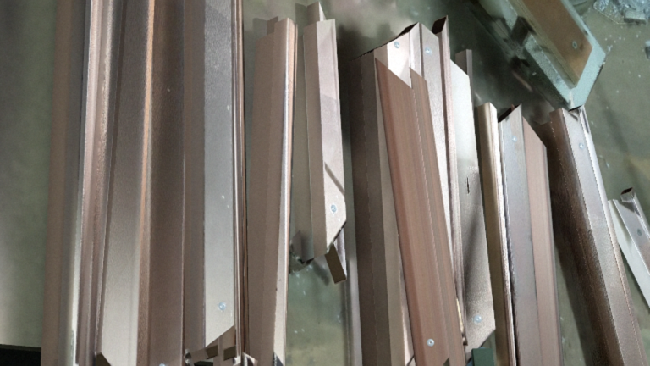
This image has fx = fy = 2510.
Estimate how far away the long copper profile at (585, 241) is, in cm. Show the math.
Actual size ≈ 6.2 cm
Edges: (565, 246), (616, 234)
Size in pixels = √((616 − 565)² + (246 − 234)²) = 52 px
Distance from the camera = focal length × actual size / size in pixels = 2510 × 6.2 / 52 = 299.3 cm
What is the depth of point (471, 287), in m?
2.814
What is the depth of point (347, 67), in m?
2.858
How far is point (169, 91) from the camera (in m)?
2.624
